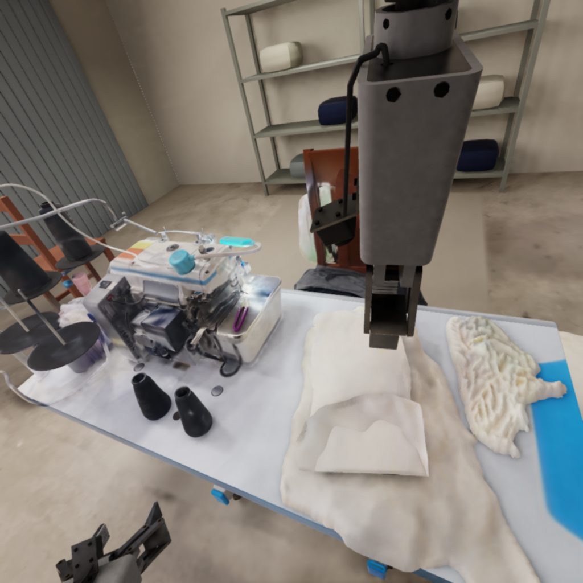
Looking at this photo, what's the depth of the white cloth at pixel (369, 387)?
approximately 55.1cm
I want the one farther from the camera, the spot at (152, 402) or the dark grey cloth at pixel (332, 278).
the dark grey cloth at pixel (332, 278)
Give the 3D distance separating the black thread cone at pixel (144, 389) and the white cloth at pixel (369, 387).
approximately 43.9cm
Please tell me the depth of the black thread cone at pixel (144, 389) as seen from the camera.
approximately 62.7cm
Camera-to-spot at (316, 225) range?
approximately 21.6cm
Compute the norm of the vector from the dark grey cloth at pixel (332, 278) to the spot at (363, 552).
approximately 100.4cm
Which is more close to camera, the spot at (202, 291) or the spot at (427, 429)?
the spot at (427, 429)
Depth estimate for the spot at (105, 560), please.
approximately 39.3cm
